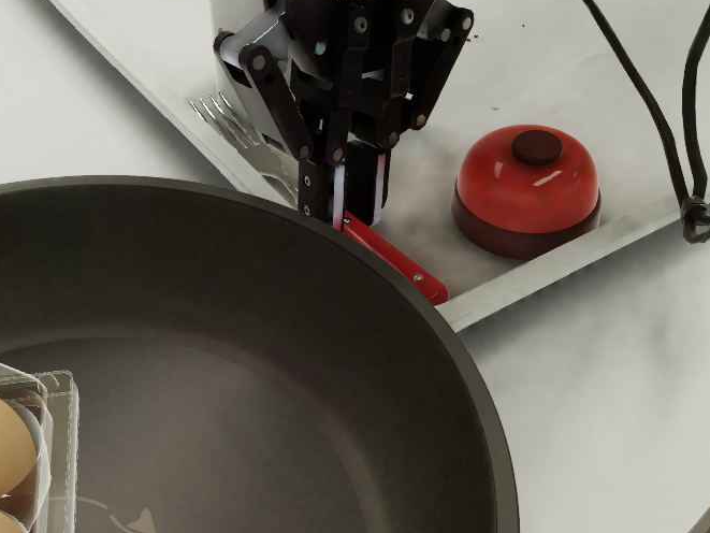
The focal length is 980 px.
* **farther from camera (the point at 56,35 vs the red dome seen at 520,202):** The point at 56,35.
* **sensor-to-point at 576,106 distance:** 55 cm.
* **farther from viewpoint the point at 296,472 vs the point at 90,20:** The point at 90,20.
